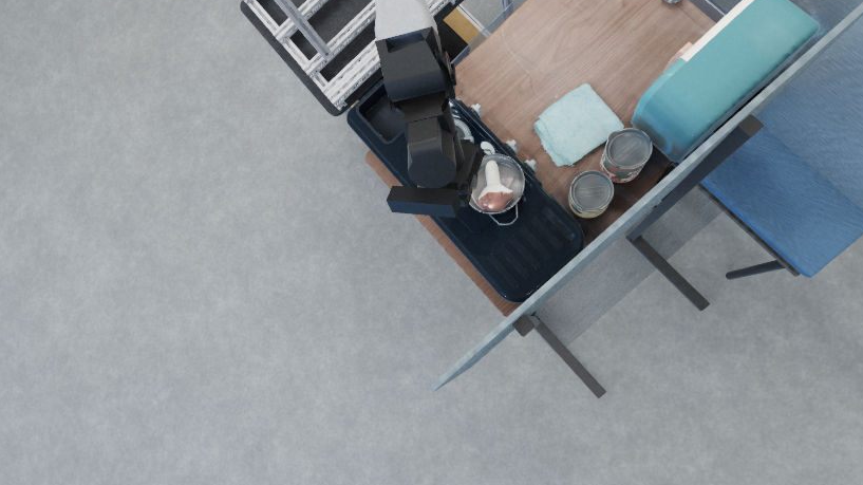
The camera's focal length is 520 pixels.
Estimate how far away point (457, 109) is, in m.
0.899
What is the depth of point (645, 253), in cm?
147.3
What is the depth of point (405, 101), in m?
0.631
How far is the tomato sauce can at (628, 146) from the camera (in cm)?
86.7
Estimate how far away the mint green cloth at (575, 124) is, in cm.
84.2
